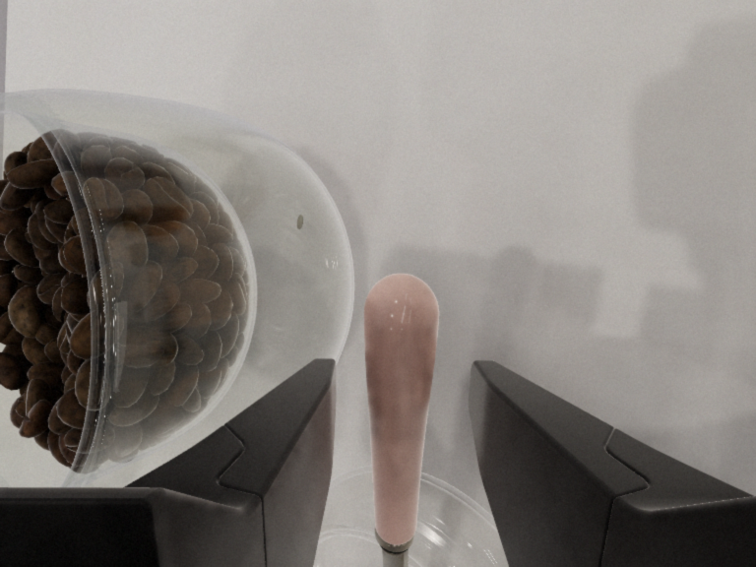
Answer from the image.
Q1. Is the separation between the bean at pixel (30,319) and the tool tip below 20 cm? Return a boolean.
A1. True

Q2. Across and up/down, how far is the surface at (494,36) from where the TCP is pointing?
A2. 2.3 cm right and 6.6 cm up.

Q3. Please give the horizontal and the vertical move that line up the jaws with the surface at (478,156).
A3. 2.1 cm right and 3.9 cm up.

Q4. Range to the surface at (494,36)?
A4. 13.1 cm.

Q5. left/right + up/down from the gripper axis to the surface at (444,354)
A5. 1.3 cm right and 1.1 cm down.

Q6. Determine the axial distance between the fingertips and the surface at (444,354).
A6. 3.5 cm.

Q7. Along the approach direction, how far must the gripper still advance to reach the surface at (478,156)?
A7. 4.1 cm.

